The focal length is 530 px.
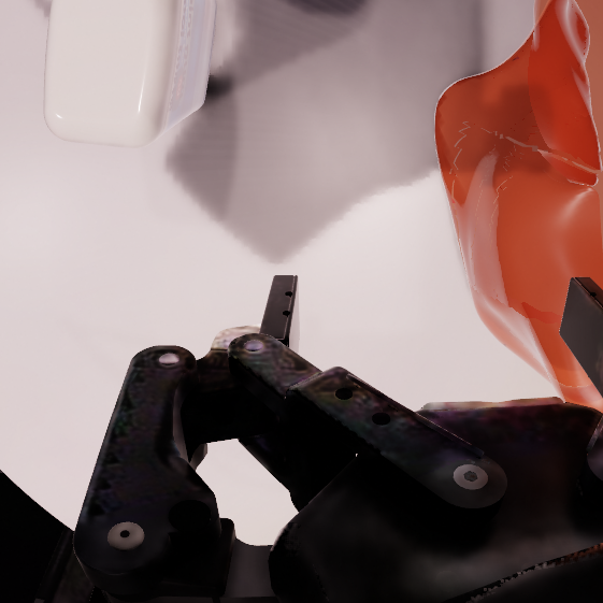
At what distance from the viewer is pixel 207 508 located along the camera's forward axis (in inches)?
2.88

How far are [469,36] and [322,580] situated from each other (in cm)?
22.7

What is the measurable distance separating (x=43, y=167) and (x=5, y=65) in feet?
0.193

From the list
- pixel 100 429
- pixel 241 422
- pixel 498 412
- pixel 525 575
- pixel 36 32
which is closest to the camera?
pixel 525 575

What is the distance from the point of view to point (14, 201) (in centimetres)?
25.6

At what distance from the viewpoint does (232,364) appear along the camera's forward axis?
0.112 meters

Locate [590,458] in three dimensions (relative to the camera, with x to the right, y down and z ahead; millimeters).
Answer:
(46, 26, 73)

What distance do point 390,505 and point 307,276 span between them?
200mm

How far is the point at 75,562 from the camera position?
1275 millimetres

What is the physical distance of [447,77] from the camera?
22.1 centimetres

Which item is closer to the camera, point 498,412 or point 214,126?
point 498,412

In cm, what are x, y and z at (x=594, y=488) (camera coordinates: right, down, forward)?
(4.5, 3.0, 7.0)

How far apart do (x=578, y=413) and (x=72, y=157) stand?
0.247m

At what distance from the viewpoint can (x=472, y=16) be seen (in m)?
0.206

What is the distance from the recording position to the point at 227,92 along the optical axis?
0.228 meters

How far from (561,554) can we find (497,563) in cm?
1.0

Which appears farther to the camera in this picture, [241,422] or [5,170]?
[5,170]

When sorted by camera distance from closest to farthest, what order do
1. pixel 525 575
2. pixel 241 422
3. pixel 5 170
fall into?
pixel 525 575
pixel 241 422
pixel 5 170

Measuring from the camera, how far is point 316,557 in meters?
0.068

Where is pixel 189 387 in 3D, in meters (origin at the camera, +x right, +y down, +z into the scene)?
(-0.023, 0.018, 0.108)

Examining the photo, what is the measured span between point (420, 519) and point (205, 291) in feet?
0.715

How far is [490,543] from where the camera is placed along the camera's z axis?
0.223ft

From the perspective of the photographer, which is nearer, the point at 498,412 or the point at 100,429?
the point at 498,412
